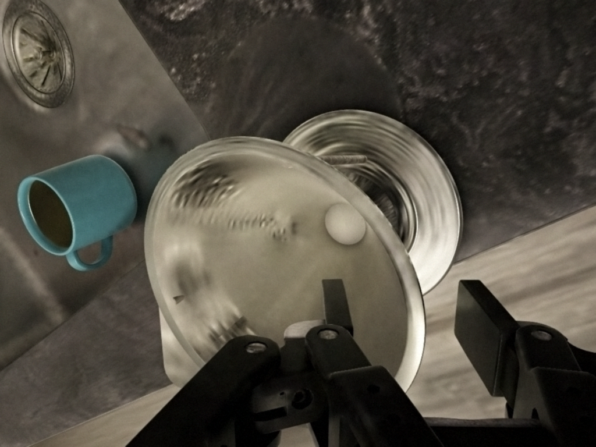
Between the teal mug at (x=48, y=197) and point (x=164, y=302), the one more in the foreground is point (x=164, y=302).
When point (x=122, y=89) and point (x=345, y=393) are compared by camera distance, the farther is point (x=122, y=89).
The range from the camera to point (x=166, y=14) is 24.5 centimetres.
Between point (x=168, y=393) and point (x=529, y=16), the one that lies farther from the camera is point (x=168, y=393).
